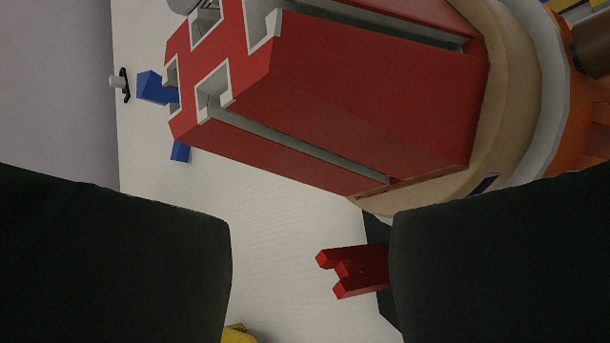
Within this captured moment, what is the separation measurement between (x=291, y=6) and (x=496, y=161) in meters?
0.06

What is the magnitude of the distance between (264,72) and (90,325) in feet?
0.17

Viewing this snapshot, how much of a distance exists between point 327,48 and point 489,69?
0.157 ft

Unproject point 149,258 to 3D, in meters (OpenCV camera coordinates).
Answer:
(-0.014, 0.008, 0.041)

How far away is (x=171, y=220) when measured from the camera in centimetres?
4.7

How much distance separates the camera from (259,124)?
0.330ft

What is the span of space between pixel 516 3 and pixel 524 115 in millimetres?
33

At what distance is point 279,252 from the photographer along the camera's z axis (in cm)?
33.5

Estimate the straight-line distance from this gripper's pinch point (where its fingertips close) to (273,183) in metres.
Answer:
0.27

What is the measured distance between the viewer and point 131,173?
578 mm

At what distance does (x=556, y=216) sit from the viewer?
0.03 metres

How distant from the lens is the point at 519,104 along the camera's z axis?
4.13 inches

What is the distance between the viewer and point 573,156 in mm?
120

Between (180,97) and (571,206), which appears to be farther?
(180,97)

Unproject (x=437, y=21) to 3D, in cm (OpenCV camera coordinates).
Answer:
(2.9, -3.3, 9.7)

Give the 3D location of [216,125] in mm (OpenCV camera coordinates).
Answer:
(-18, -10, 92)

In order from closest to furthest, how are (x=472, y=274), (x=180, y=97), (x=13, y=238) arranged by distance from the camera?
(x=13, y=238) < (x=472, y=274) < (x=180, y=97)

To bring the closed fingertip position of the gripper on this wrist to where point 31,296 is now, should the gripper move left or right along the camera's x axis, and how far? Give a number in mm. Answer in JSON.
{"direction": "left", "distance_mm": 16}

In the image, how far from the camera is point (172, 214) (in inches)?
1.85

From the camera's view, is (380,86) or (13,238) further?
(380,86)

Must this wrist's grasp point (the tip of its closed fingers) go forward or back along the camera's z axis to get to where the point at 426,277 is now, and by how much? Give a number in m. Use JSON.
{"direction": "back", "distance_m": 0.017}

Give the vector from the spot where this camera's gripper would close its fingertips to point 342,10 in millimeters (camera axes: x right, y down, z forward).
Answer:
(6, -37, 9)

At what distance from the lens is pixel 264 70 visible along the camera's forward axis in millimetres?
74

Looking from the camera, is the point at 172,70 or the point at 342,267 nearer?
the point at 172,70

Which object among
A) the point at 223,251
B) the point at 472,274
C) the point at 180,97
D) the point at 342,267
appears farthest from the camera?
the point at 342,267

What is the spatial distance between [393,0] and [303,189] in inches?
9.00

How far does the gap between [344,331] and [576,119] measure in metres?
0.21
